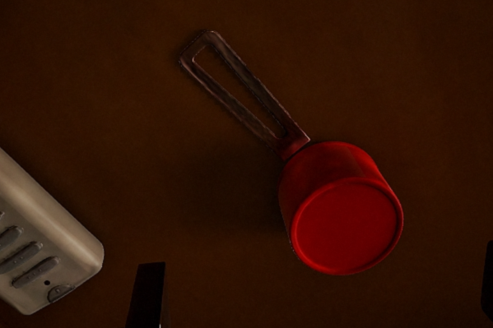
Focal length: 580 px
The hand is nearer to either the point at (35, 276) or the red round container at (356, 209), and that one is the red round container at (356, 209).
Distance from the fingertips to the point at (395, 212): 9.0 centimeters.
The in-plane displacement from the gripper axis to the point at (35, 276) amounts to 10.7 centimeters to the left and 4.9 centimeters down.
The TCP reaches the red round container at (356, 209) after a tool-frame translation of 3.3 centimeters to the right, 1.2 centimeters down and 7.3 centimeters forward.
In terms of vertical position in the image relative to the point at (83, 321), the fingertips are further up.
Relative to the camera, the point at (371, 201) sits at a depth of 24.3 centimeters.
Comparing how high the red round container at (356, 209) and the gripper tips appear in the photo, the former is higher.
